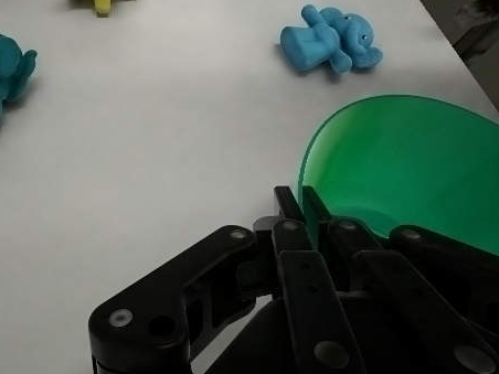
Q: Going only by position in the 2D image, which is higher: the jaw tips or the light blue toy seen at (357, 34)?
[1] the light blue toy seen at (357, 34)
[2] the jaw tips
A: 1
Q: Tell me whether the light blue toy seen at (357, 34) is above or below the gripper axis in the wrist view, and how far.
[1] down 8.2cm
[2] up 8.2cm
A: 2
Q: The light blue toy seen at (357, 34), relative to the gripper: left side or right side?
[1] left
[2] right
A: 2
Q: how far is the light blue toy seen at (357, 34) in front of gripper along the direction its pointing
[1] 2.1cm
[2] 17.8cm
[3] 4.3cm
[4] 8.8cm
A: 2
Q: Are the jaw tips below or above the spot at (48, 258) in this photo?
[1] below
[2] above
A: 2
